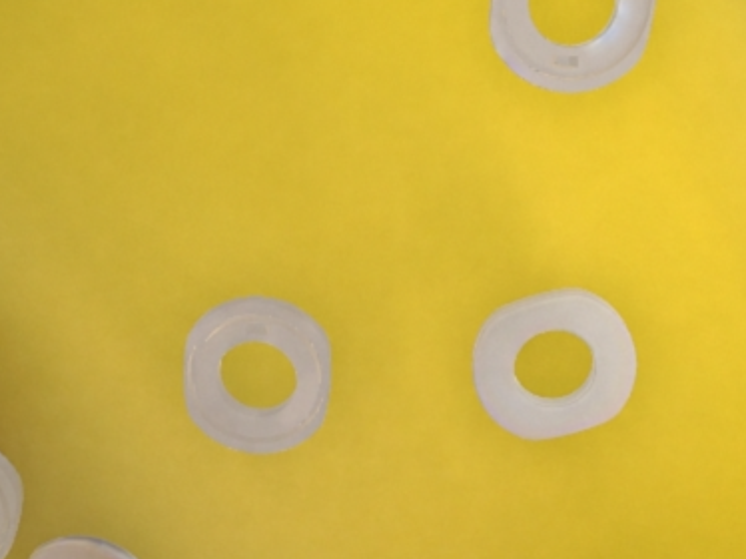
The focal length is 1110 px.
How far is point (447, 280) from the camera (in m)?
0.184
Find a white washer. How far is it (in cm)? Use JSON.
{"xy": [603, 344], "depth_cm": 18.2}
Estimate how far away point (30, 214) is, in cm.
18.2
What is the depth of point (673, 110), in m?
0.174
